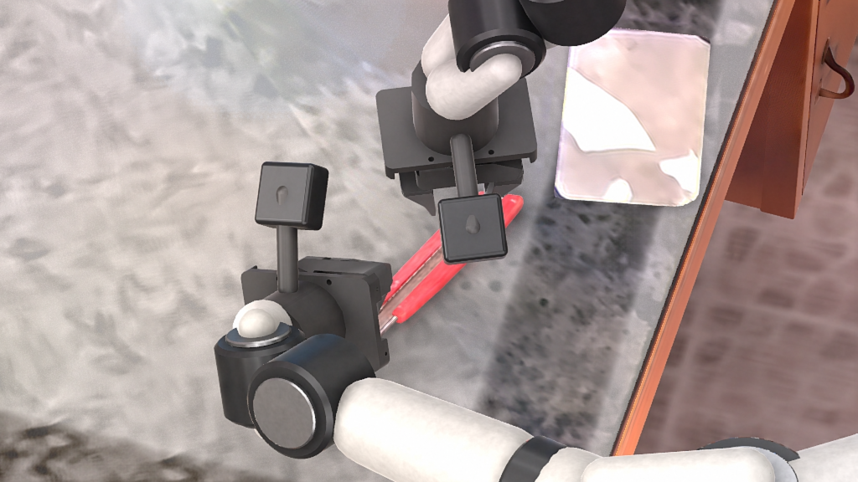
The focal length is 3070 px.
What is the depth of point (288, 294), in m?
2.00
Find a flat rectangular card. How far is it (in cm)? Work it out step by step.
Position in the image: (637, 149)
Edge pixels: (562, 111), (704, 122)
Apparent size = √((704 − 562)² + (122 − 111)²) = 142 px
Real size ≈ 10.2 cm
Distance = focal length × real size / apparent size = 3070 × 10.2 / 142 = 220.5 cm
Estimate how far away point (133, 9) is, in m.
2.29
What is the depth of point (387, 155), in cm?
203.6
